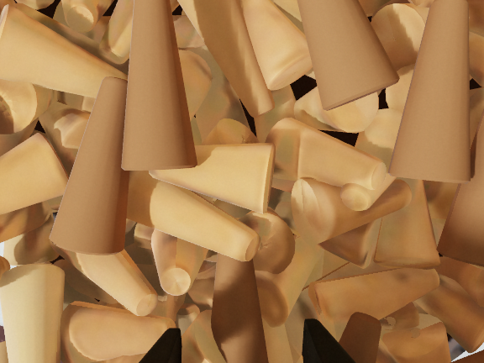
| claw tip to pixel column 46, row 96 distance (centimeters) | 8.0 |
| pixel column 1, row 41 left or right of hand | left |
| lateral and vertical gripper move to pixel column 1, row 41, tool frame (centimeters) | 5.3 to the left, 6.8 up |
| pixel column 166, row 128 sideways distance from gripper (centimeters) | 1.7 to the left |
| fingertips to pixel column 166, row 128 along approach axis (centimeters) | 0.9 |
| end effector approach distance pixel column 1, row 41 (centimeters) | 1.8 |
